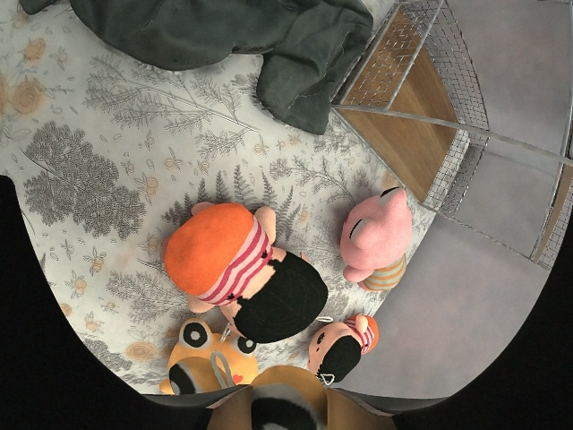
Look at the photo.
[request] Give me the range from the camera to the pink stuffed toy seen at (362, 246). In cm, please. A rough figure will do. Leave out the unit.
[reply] 30
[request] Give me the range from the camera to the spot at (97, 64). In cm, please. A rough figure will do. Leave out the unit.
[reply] 15
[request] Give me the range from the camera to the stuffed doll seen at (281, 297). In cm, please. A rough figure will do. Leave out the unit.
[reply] 24
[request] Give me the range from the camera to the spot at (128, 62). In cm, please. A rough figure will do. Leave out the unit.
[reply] 16
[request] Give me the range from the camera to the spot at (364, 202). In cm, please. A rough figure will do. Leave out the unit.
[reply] 35
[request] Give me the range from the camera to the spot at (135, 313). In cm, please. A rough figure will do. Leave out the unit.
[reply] 25
